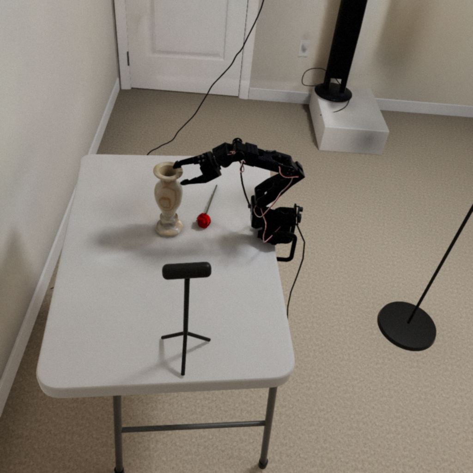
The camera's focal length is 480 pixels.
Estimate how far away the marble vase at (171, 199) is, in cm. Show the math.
True size ~ 6.8 cm
Edge pixels: (155, 199), (181, 199)
Size in the image = 181 - 155 = 26 px
Depth = focal length * true size / size in the image = 480 * 6.8 / 26 = 125.5 cm
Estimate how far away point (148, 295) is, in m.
1.160
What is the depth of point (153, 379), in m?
1.004
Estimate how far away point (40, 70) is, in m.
1.906
